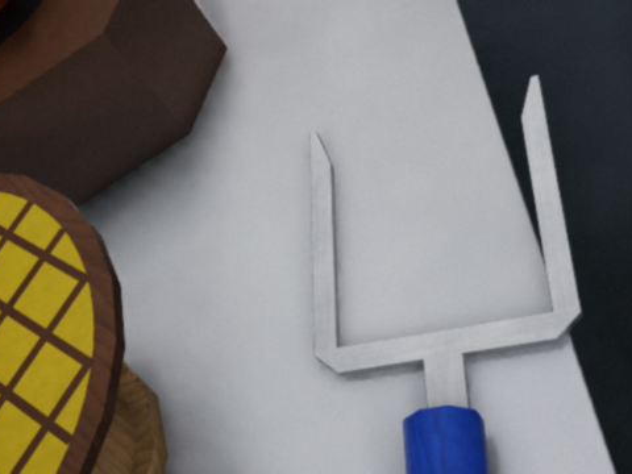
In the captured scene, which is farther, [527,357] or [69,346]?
[527,357]

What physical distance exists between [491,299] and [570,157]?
88.9 cm

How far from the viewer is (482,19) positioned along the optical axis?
1321 mm

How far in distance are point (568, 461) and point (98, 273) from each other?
15.5 cm

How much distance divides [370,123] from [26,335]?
0.560 feet

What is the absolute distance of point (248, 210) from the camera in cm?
38.0

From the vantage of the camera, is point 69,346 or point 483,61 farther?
point 483,61

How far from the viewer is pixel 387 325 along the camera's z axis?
331mm

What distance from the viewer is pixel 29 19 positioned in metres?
0.376

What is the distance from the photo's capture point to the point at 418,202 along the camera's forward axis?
351mm

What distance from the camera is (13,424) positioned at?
0.842 ft

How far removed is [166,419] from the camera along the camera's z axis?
347mm

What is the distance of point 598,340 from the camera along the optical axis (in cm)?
104.1

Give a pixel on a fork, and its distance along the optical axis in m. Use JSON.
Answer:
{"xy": [447, 436], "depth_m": 0.278}

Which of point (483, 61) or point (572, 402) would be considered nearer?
point (572, 402)

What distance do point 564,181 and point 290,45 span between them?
802 millimetres

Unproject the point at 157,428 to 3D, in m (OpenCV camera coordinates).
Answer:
(-0.059, 0.072, 0.339)

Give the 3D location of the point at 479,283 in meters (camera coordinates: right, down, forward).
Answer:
(0.058, 0.017, 0.325)
